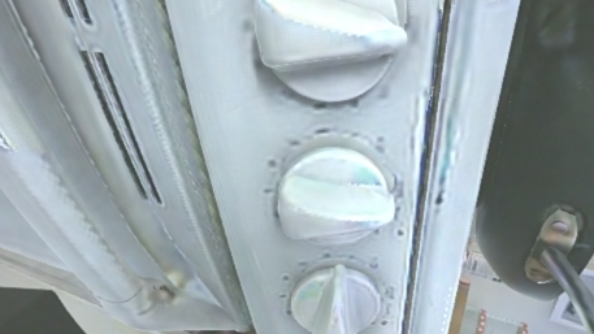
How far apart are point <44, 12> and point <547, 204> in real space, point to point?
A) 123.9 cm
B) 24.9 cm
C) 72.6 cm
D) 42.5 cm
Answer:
B) 24.9 cm
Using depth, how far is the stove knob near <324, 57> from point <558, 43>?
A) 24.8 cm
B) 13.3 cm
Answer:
B) 13.3 cm
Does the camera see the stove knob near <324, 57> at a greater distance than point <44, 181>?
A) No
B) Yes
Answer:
A) No
